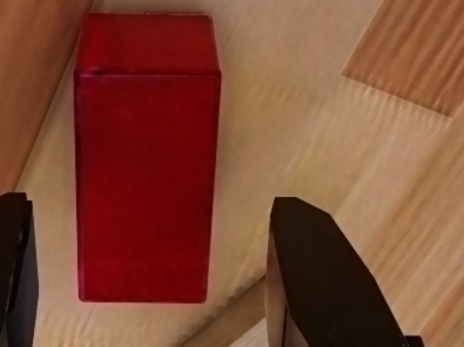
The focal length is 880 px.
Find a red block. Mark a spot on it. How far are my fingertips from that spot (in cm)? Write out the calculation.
Where the fingertips would meet: pixel (151, 235), depth ≈ 17.6 cm
Red block: pixel (165, 69), depth ≈ 17.4 cm
Forward = object depth - fingertip depth = 17.4 - 17.6 = -0.2 cm
Right of the fingertips ≈ 0.3 cm
Down from the fingertips ≈ -3.3 cm
Distance = sqrt(forward^2 + right^2 + down^2) = sqrt((-0.2)^2 + 0.3^2 + (-3.3)^2) = 3.3 cm
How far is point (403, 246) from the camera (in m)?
0.233
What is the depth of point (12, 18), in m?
0.201
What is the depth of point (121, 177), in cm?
18.5
